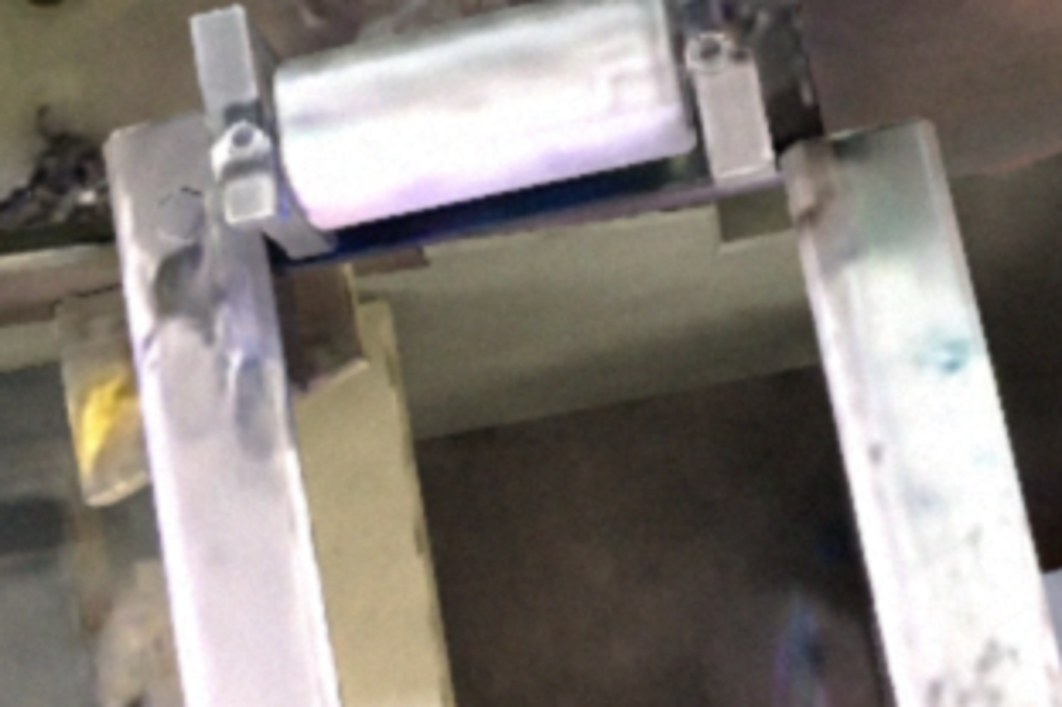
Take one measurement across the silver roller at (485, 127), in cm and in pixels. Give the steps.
Actual size ≈ 4.9 cm
Edges: (462, 20), (500, 190)
Size in the image = √((500 - 462)² + (190 - 20)²) = 174 px
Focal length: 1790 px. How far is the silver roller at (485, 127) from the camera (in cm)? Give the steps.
Distance from the camera = focal length · actual size / size in the image = 1790 · 4.9 / 174 = 50.4 cm
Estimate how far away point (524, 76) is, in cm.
49.0
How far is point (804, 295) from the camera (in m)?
1.030
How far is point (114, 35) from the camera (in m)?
0.782
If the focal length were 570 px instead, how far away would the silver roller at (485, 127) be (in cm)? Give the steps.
Distance from the camera = focal length · actual size / size in the image = 570 · 4.9 / 174 = 16.1 cm
